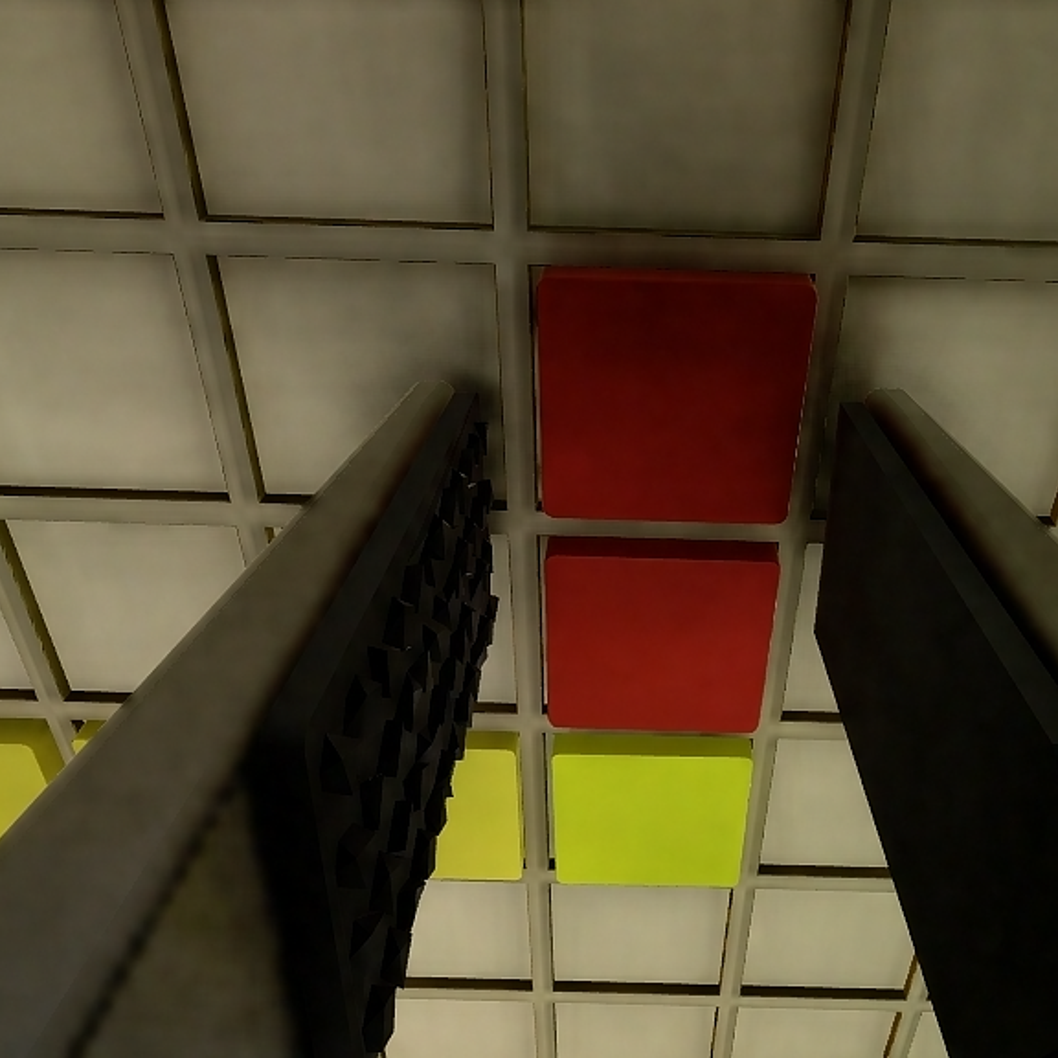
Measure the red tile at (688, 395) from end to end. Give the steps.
Real span ≈ 2.5 cm
Endpoints: (538, 391), (804, 399)
Span in the image = √((804 − 538)² + (399 − 391)²) = 266 px
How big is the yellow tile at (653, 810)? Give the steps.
Real span ≈ 2.5 cm
Endpoints: (553, 807), (747, 813)
Span in the image = √((747 − 553)² + (813 − 807)²) = 194 px
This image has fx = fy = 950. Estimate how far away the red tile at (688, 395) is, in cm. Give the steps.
Distance = focal length × real span / span in the image = 950 × 2.5 / 266 = 8.9 cm
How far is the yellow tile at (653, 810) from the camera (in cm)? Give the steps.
Distance = focal length × real span / span in the image = 950 × 2.5 / 194 = 12.2 cm
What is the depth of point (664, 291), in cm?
8.5
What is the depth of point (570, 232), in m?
0.085
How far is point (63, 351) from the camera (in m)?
0.094
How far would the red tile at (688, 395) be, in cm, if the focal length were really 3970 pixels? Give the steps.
Distance = focal length × real span / span in the image = 3970 × 2.5 / 266 = 37.3 cm
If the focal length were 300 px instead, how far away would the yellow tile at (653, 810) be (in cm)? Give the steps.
Distance = focal length × real span / span in the image = 300 × 2.5 / 194 = 3.9 cm
